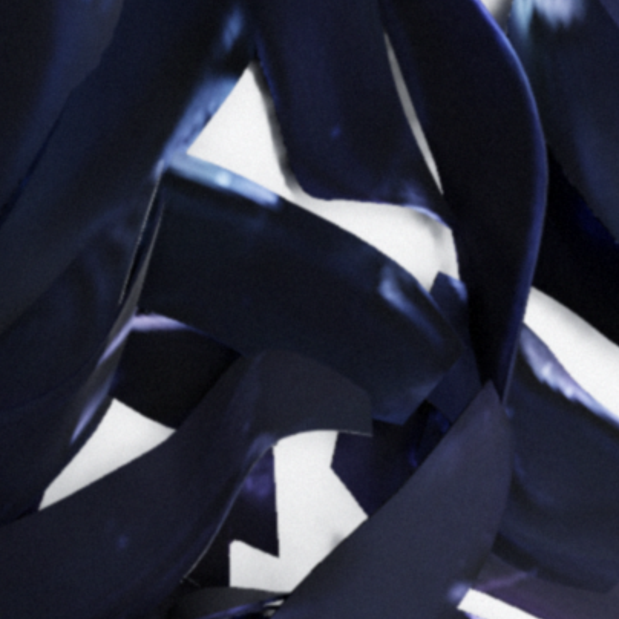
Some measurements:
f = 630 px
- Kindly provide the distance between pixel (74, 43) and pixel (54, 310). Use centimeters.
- ~7.2 cm.
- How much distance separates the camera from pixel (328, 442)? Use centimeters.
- ~24.2 cm.
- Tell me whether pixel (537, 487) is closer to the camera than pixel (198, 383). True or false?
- False.
